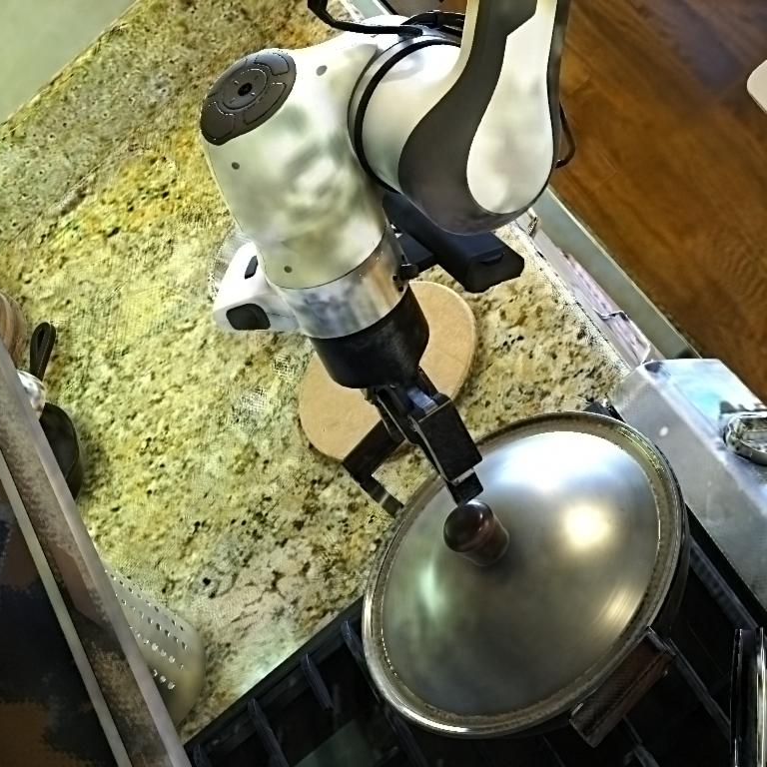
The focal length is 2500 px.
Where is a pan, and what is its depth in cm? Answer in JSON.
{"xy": [628, 686], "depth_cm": 165.3}
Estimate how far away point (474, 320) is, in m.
2.128
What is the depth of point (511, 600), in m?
1.759
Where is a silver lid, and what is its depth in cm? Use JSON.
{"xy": [461, 583], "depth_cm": 179.2}
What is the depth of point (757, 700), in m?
1.597
